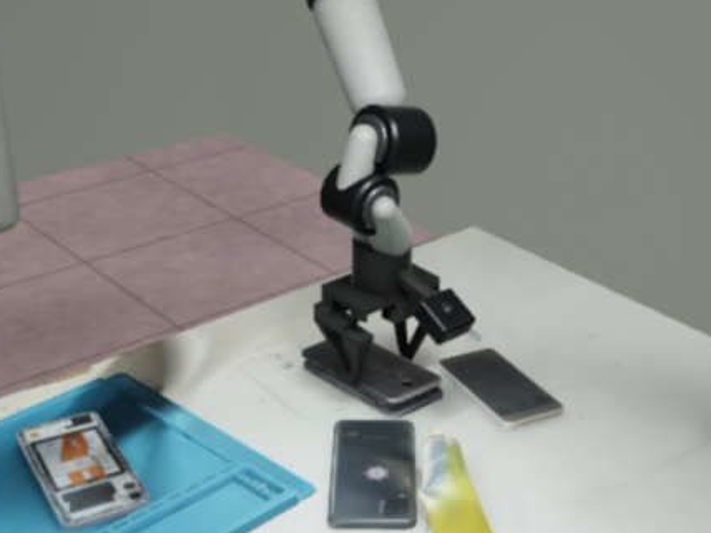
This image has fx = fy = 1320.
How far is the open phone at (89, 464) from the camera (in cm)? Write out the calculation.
Physical size ≈ 8.1 cm
Edge pixels: (41, 489), (119, 449)
Apparent size = √((119 − 41)² + (489 − 449)²) = 88 px
Distance from the camera = focal length × physical size / apparent size = 1320 × 8.1 / 88 = 121.5 cm
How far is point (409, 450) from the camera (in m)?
1.214
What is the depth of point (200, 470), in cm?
119.2
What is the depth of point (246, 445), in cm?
122.8
